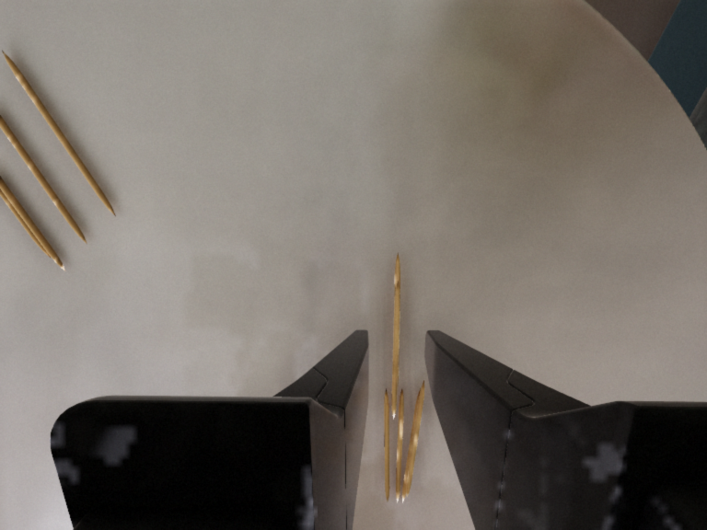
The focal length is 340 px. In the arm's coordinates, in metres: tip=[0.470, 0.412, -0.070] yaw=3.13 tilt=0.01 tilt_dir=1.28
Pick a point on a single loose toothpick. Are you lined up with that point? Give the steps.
Single loose toothpick: at (27, 88)
Going straight down, the gripper lands at: (389, 312)
Error right in the image ≈ -0.126 m
Error up in the image ≈ 0.083 m
Image right, in the arm's axes = (cos(yaw), sin(yaw)) = (cos(3.13), sin(3.13)) = (-1.000, 0.012)
Image up, in the arm's axes = (-sin(yaw), cos(yaw)) = (-0.012, -1.000)
Move = error right × image right + error up × image up = -0.126 × (-1.000, 0.012) + 0.083 × (-0.012, -1.000) = (0.125, -0.085) m
Target = tip + move = (0.470, 0.412) + (0.125, -0.085) = (0.595, 0.327) m
Length of the move = √(0.125² + (-0.085)²) = 0.151 m
Lined up (within 0.02 m)? 0.151 ≥ 0.02, so no
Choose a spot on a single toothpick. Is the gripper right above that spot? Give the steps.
Single toothpick: at (51, 190)
Going straight down, the gripper lands at: (389, 312)
Error right in the image ≈ -0.127 m
Error up in the image ≈ 0.049 m
Image right, in the arm's axes = (cos(yaw), sin(yaw)) = (cos(3.13), sin(3.13)) = (-1.000, 0.012)
Image up, in the arm's axes = (-sin(yaw), cos(yaw)) = (-0.012, -1.000)
Move = error right × image right + error up × image up = -0.127 × (-1.000, 0.012) + 0.049 × (-0.012, -1.000) = (0.126, -0.051) m
Target = tip + move = (0.470, 0.412) + (0.126, -0.051) = (0.596, 0.361) m
Length of the move = √(0.126² + (-0.051)²) = 0.136 m
Lined up (within 0.02 m)? 0.136 ≥ 0.02, so no
